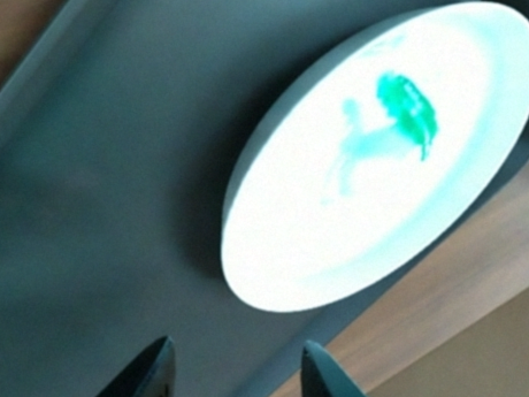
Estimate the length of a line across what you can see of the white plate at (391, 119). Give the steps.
Actual size ≈ 17.6 cm
Edge pixels: (233, 291), (514, 10)
Size in the image = √((514 − 233)² + (291 − 10)²) = 397 px
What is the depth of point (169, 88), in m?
0.133
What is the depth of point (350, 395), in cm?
8.2
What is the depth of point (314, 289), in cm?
24.0
